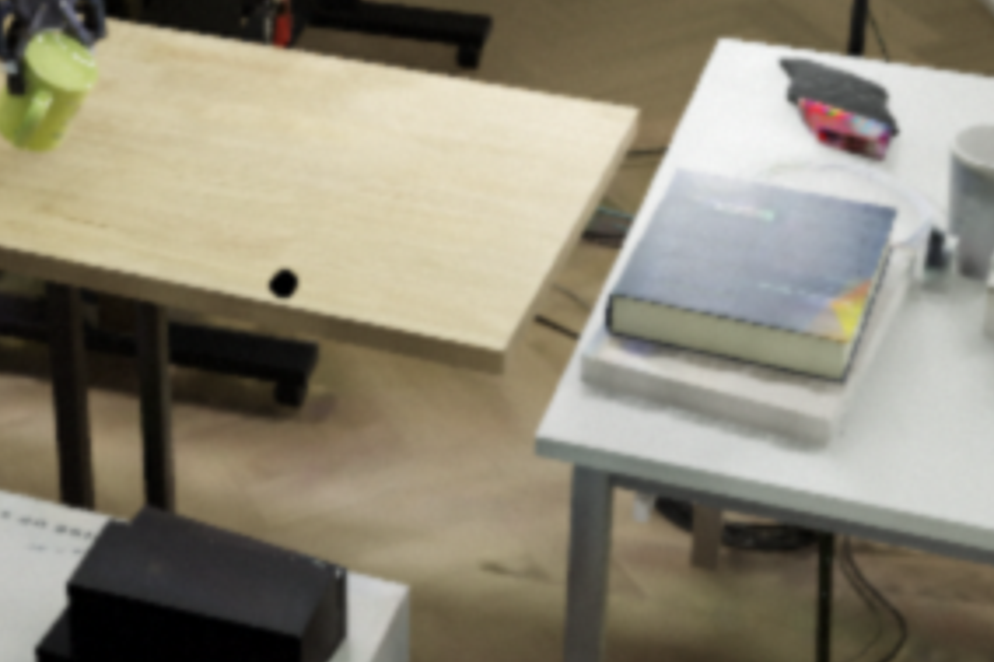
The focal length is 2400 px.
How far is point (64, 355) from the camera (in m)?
2.667
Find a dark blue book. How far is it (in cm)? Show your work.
Location: (701, 278)
Endpoints: (633, 246), (874, 297)
Size in the image = √((874 − 633)² + (297 − 246)²) = 246 px
Real size ≈ 22.0 cm
Distance from the camera = focal length × real size ÷ size in the image = 2400 × 22.0 ÷ 246 = 214.6 cm
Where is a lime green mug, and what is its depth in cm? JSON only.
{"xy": [57, 75], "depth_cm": 247.7}
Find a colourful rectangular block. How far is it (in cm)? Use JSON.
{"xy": [848, 127], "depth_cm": 249.4}
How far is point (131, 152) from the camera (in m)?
2.603
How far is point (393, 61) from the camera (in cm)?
424.8
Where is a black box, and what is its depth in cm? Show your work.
Location: (225, 621)
Endpoints: (70, 581), (335, 642)
Size in the image = √((335 − 70)² + (642 − 581)²) = 272 px
Real size ≈ 22.3 cm
Distance from the camera = focal length × real size ÷ size in the image = 2400 × 22.3 ÷ 272 = 196.8 cm
